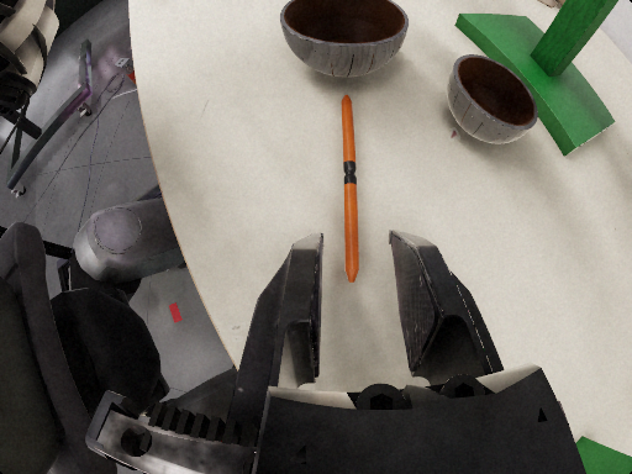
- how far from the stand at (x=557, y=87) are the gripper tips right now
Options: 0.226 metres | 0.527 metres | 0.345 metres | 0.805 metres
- 0.226 metres
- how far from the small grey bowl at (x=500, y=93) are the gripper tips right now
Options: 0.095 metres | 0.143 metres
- 0.143 metres
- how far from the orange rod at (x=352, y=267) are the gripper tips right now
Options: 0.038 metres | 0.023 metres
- 0.023 metres
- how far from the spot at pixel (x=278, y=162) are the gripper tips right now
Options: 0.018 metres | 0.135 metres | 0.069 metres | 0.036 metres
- 0.069 metres
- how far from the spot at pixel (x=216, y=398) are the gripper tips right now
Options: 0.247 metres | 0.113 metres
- 0.247 metres
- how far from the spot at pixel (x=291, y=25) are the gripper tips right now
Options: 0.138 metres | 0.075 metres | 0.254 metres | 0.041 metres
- 0.138 metres
